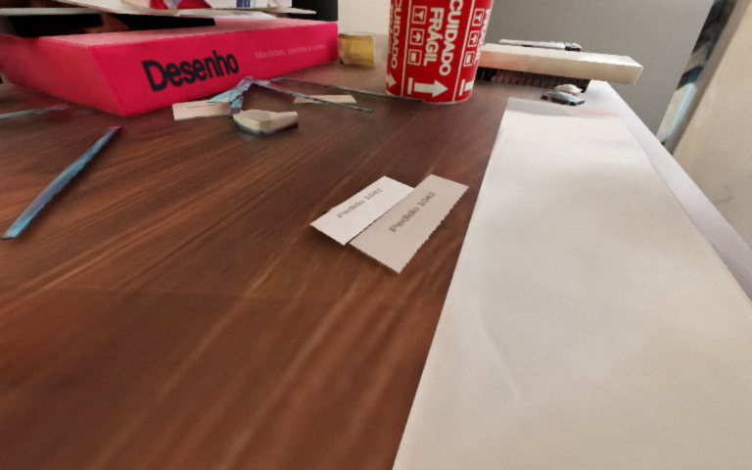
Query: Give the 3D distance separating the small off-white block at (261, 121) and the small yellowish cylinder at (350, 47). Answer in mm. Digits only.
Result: 270
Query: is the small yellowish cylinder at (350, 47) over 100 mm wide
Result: no
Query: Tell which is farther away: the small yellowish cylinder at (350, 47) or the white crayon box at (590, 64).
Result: small yellowish cylinder
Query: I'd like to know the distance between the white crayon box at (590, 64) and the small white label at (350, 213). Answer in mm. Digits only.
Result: 350
